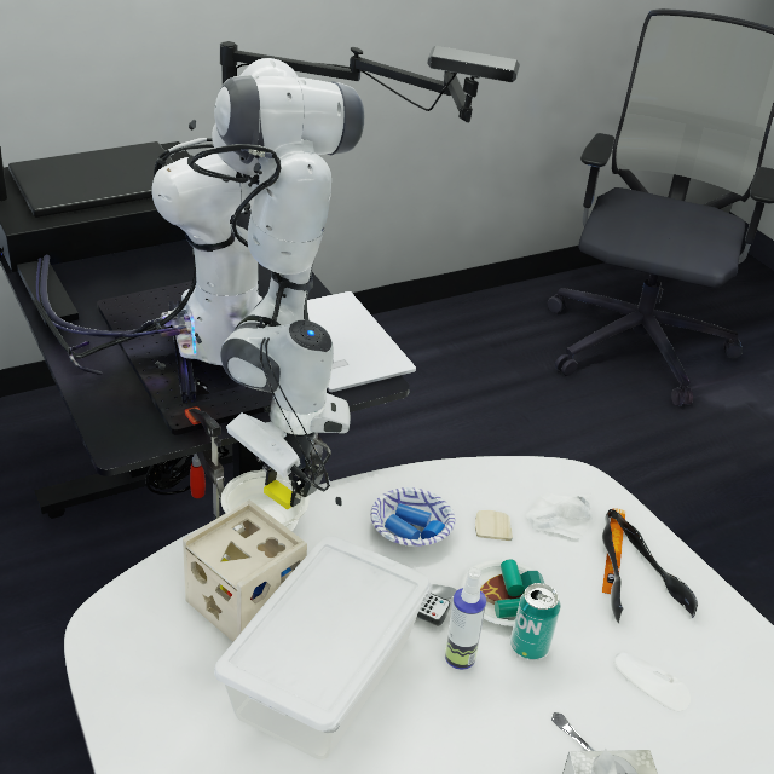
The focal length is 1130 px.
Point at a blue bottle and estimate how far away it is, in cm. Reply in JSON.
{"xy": [465, 648], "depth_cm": 176.5}
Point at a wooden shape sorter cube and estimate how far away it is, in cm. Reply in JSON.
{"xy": [258, 552], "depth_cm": 178.9}
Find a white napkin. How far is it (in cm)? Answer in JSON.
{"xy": [548, 508], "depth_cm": 208.9}
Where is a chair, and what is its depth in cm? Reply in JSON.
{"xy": [619, 230], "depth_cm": 357.6}
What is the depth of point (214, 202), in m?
1.87
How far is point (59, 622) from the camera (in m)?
2.77
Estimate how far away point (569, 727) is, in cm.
172.0
